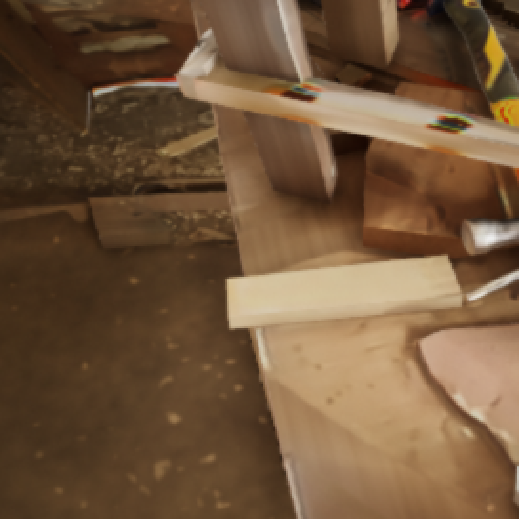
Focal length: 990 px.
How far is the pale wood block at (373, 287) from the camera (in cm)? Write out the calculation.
Actual span ≈ 14.8 cm
Edge pixels: (227, 302), (457, 280)
Span in pixels = sqrt((457 - 227)^2 + (302 - 280)^2) = 231 px
Distance from the camera = focal length * actual span / span in pixels = 990 * 14.8 / 231 = 63.4 cm
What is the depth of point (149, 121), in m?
2.275
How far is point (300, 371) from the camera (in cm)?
60.1
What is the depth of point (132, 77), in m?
2.383
